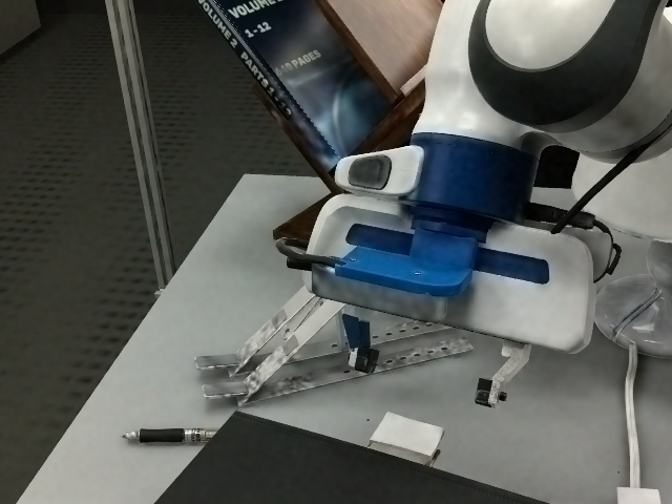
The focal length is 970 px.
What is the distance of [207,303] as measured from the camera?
3.378ft

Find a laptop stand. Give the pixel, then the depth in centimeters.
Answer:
(299,334), 87.6 centimeters

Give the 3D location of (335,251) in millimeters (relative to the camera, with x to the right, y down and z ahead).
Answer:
(0, 0, 680)

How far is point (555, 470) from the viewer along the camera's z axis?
787 mm

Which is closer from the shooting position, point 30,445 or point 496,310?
point 496,310

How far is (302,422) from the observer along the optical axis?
0.86 m

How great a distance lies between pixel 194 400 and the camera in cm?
89.2

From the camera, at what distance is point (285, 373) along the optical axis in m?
0.92

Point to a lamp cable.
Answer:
(633, 351)

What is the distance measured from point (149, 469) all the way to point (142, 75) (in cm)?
59.7

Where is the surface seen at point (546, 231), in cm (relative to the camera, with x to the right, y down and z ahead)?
(13.5, -1.3, 62.6)

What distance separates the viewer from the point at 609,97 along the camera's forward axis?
20.33 inches

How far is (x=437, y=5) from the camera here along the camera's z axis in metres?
1.00

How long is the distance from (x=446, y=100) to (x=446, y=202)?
6.9cm

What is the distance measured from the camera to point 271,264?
1.09 metres

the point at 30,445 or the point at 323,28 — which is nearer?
the point at 323,28

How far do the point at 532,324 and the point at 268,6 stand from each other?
0.56 meters

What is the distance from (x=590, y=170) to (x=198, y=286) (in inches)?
17.32

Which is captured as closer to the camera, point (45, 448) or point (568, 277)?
point (568, 277)
